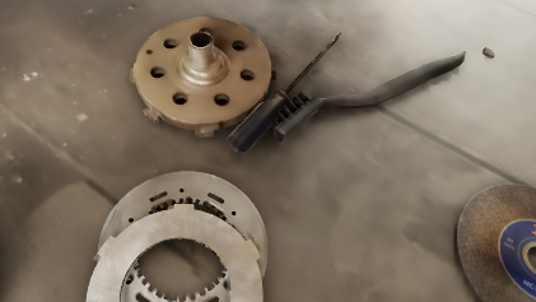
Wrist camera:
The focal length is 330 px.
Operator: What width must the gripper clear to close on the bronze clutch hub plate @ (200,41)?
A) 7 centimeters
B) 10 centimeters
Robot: B
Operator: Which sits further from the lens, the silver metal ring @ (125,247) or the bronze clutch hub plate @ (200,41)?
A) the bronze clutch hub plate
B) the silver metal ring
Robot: A
